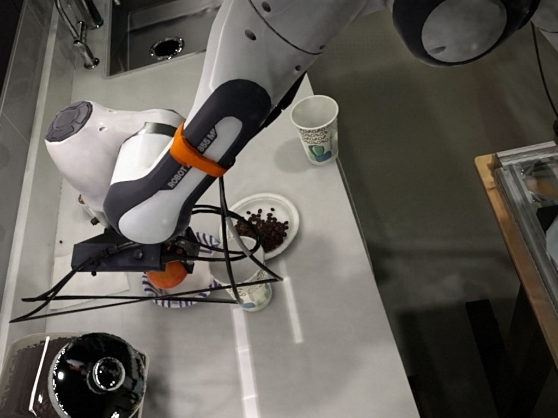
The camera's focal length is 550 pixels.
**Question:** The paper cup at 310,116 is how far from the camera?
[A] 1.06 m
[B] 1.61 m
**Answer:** [A]

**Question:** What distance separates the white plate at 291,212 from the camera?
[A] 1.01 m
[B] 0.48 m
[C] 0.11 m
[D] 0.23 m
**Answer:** [A]

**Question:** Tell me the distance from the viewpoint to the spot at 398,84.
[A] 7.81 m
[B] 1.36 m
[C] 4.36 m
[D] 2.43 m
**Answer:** [D]

